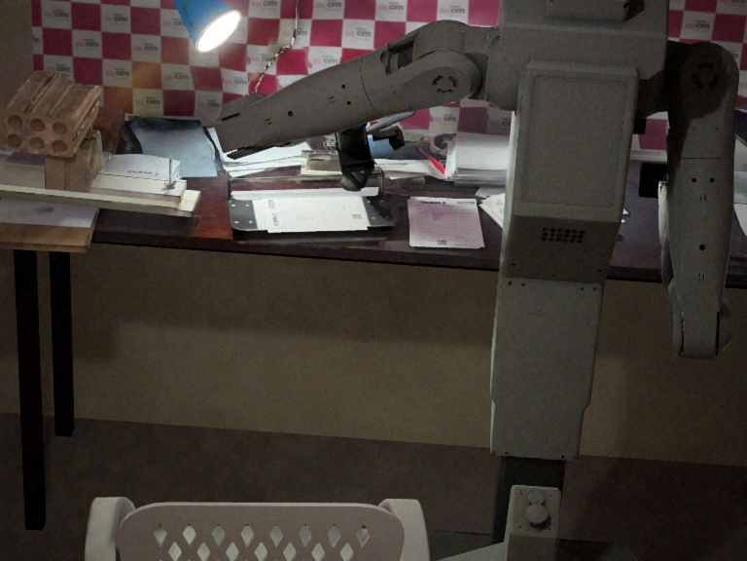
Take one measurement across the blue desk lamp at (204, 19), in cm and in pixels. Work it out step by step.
Real size ≈ 10.2 cm
Edges: (186, 28), (231, 7)
Size in the image = sqrt((231 - 186)^2 + (28 - 7)^2) = 50 px
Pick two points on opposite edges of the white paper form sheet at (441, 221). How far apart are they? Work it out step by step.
Real size ≈ 13.7 cm
Edges: (413, 221), (480, 223)
Size in the image = sqrt((480 - 413)^2 + (223 - 221)^2) = 67 px
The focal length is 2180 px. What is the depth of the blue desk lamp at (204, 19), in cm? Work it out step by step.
Depth = focal length * real size / size in the image = 2180 * 10.2 / 50 = 444.7 cm
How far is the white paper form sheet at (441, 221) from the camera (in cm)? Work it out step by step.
Depth = focal length * real size / size in the image = 2180 * 13.7 / 67 = 445.8 cm
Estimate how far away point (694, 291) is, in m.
3.715
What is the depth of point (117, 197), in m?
4.373
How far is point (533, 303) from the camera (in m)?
3.901
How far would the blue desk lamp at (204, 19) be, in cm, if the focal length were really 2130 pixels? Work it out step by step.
Depth = focal length * real size / size in the image = 2130 * 10.2 / 50 = 434.5 cm
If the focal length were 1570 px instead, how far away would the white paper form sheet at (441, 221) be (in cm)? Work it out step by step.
Depth = focal length * real size / size in the image = 1570 * 13.7 / 67 = 321.0 cm
